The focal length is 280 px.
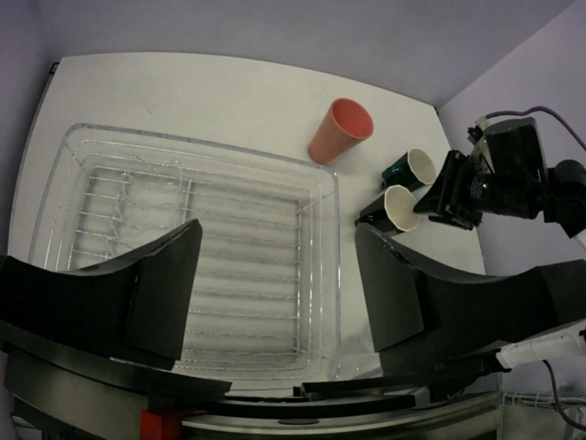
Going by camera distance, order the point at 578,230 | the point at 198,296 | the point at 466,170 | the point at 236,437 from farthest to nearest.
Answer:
1. the point at 198,296
2. the point at 466,170
3. the point at 578,230
4. the point at 236,437

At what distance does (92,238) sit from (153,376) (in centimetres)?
44.1

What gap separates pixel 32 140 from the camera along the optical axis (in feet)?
1.12

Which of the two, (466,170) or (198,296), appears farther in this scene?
(198,296)

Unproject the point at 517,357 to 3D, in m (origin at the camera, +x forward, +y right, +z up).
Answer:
(0.350, 0.418, -0.256)

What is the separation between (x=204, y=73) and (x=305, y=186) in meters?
0.33

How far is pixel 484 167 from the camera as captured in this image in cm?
35.3

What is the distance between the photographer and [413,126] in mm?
730

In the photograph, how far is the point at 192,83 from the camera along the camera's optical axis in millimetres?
501

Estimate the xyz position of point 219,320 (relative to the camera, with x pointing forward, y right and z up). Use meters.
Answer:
(0.394, -0.113, -0.153)

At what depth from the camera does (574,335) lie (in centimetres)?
24.3

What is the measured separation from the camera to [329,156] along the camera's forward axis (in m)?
0.51

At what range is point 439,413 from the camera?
27 millimetres

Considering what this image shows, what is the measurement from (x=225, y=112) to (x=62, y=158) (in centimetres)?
32.7

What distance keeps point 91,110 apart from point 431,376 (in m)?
0.60

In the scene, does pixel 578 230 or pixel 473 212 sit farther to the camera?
pixel 473 212

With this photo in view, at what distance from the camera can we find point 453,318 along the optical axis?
61 millimetres

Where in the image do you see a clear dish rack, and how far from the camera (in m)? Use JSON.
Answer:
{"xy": [337, 365], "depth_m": 0.324}

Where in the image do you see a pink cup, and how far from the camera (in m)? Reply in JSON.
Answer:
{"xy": [329, 135], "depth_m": 0.459}
